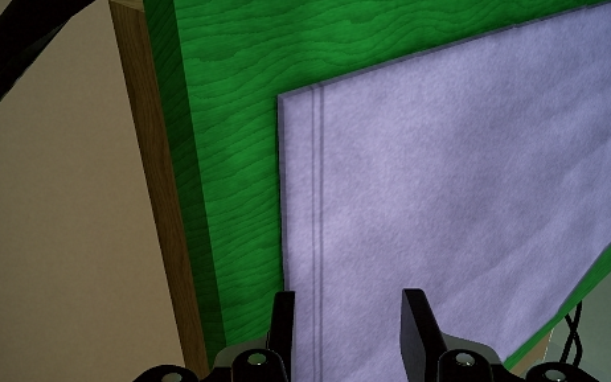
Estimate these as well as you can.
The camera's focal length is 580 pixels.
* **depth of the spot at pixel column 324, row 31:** 204 millimetres.
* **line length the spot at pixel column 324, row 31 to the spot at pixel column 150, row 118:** 97 millimetres.
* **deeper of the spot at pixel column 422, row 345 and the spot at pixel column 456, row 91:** The spot at pixel column 456, row 91.
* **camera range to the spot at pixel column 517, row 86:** 304 millimetres.
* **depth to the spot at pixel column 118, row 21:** 245 millimetres.
